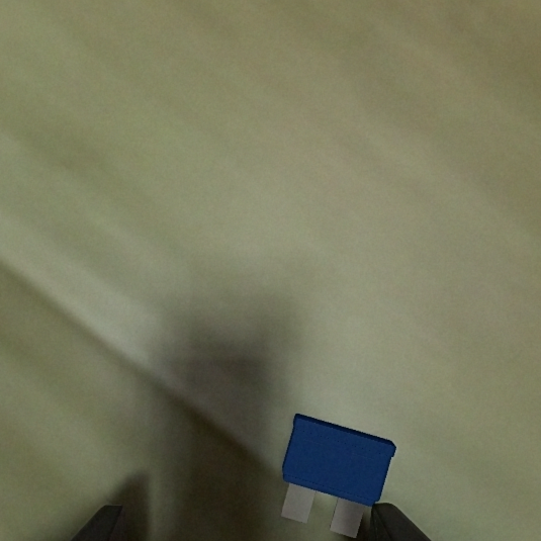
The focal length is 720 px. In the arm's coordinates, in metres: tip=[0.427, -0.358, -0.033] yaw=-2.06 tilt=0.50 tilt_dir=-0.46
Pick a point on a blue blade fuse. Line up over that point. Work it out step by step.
Blue blade fuse: pixel (323, 452)
Where the gripper would land: (249, 496)
Offset right in the image ≈ 0.014 m
Offset up in the image ≈ 0.008 m
Image right, in the arm's axes = (cos(yaw), sin(yaw)) = (cos(-2.06), sin(-2.06)) = (-0.470, -0.883)
Image up, in the arm's axes = (-sin(yaw), cos(yaw)) = (0.883, -0.470)
Move = offset right × image right + offset up × image up = 0.014 × (-0.470, -0.883) + 0.008 × (0.883, -0.470) = (0.000, -0.016) m
Target = tip + move = (0.427, -0.358) + (0.000, -0.016) = (0.427, -0.374) m
Length of the move = √(0.000² + (-0.016)²) = 0.016 m
Lined up before moving (within 0.02 m)? 0.016 < 0.02, so yes
